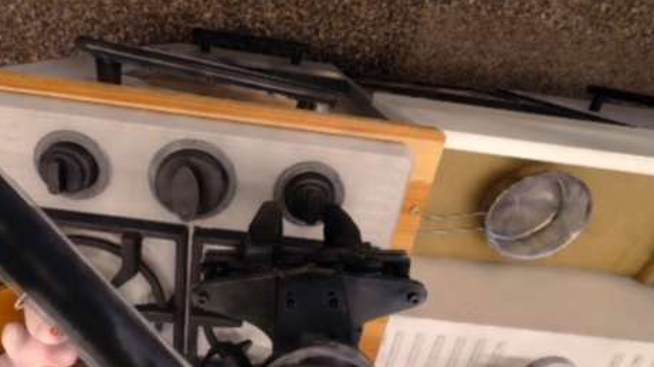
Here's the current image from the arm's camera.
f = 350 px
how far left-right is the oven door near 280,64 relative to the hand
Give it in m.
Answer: 0.018 m left
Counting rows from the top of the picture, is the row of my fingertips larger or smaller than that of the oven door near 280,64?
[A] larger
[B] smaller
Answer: [A]
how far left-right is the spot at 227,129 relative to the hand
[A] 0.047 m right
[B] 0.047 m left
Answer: [B]
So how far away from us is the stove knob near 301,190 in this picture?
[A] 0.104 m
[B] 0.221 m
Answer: [B]
